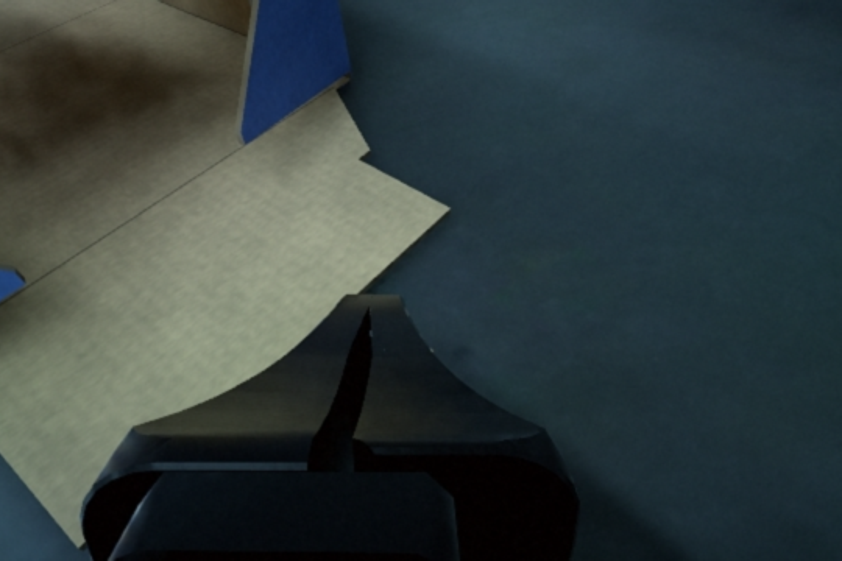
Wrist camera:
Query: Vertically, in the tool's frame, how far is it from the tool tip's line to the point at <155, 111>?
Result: To line the gripper up with the point at <155, 111> in its own frame, it must move 2.4 centimetres up.
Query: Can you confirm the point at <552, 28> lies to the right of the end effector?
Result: yes
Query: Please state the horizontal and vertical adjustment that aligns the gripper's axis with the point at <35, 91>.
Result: Pointing the fingers straight at the point at <35, 91> calls for a shift of 17.2 centimetres left and 2.9 centimetres up.
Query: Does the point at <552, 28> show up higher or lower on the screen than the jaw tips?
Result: The point at <552, 28> is higher in the photo.
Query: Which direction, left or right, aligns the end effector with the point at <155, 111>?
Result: To center on the point at <155, 111>, the arm must translate left.
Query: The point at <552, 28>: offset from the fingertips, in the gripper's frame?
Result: The hand-frame displacement from the fingertips to the point at <552, 28> is 8.0 centimetres right, 5.6 centimetres up and 19.7 centimetres forward.
